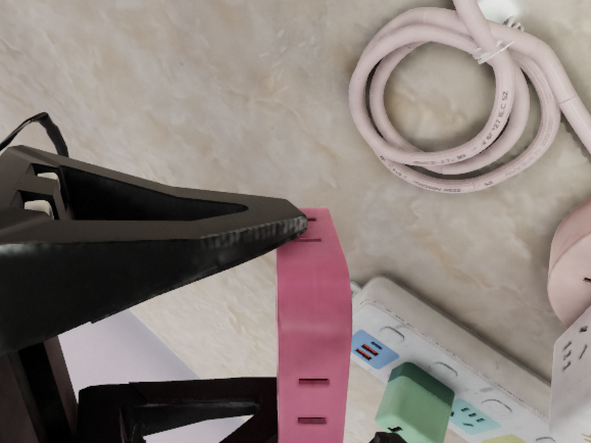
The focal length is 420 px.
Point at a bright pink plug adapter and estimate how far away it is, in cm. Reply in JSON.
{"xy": [307, 340], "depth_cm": 9.4}
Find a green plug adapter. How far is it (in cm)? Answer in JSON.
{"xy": [423, 415], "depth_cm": 28.4}
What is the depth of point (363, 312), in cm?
30.1
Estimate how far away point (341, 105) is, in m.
0.24
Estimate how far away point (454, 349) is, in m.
0.29
